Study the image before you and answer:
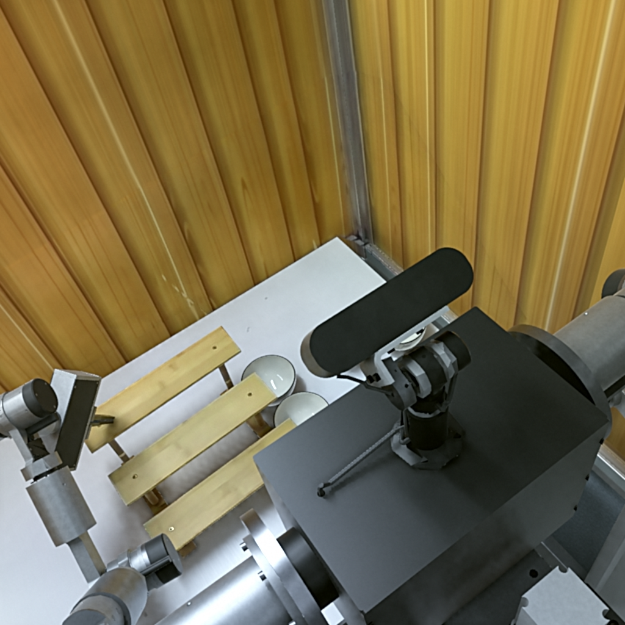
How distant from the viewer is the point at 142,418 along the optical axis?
4.068ft

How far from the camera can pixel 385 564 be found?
56.8 centimetres

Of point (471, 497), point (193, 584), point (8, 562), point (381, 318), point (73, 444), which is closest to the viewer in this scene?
point (381, 318)

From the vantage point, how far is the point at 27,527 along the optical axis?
1325mm

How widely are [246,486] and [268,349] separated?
14.53 inches

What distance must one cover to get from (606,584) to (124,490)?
1.334 meters

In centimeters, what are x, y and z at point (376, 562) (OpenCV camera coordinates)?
(5.5, 21.2, 57.0)

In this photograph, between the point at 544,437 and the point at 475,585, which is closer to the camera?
the point at 544,437

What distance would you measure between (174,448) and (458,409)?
0.729m

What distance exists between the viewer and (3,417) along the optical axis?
897mm

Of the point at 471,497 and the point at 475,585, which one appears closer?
the point at 471,497

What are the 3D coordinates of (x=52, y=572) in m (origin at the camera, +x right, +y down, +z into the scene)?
(-0.487, 0.486, 1.259)

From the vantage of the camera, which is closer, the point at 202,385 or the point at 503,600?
the point at 503,600

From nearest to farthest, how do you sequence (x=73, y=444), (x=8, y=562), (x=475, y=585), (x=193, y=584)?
(x=475, y=585) → (x=73, y=444) → (x=193, y=584) → (x=8, y=562)

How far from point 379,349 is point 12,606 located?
41.60 inches

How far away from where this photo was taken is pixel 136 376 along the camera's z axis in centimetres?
151.7

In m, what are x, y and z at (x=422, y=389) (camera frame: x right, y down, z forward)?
(0.087, 0.061, 0.534)

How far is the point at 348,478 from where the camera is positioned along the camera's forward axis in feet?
2.039

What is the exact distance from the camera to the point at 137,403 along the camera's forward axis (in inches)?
49.56

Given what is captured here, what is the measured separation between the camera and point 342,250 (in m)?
1.668

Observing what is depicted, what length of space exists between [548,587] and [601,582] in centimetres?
126.1

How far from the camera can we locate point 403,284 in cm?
53.7

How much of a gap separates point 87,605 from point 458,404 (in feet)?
1.381
